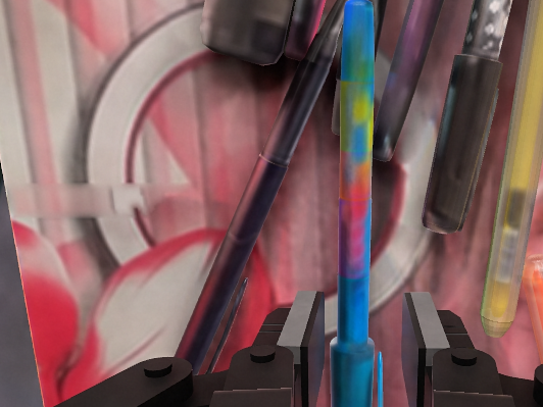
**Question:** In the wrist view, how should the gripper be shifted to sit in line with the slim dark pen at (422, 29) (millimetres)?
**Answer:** Right by 15 mm, up by 78 mm.

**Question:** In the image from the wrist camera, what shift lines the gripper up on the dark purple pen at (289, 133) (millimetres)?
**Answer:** Left by 20 mm, up by 51 mm.

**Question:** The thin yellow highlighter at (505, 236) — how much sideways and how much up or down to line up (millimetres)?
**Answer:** Right by 40 mm, up by 23 mm.

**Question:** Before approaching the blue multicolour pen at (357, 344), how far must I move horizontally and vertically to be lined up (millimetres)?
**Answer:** Left by 2 mm, down by 9 mm.

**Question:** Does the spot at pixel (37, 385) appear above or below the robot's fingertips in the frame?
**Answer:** Below.

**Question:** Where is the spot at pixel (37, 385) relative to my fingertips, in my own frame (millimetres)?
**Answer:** Left by 218 mm, down by 129 mm, forward by 204 mm.

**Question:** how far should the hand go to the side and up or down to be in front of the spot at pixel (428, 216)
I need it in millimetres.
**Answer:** Right by 18 mm, up by 28 mm.

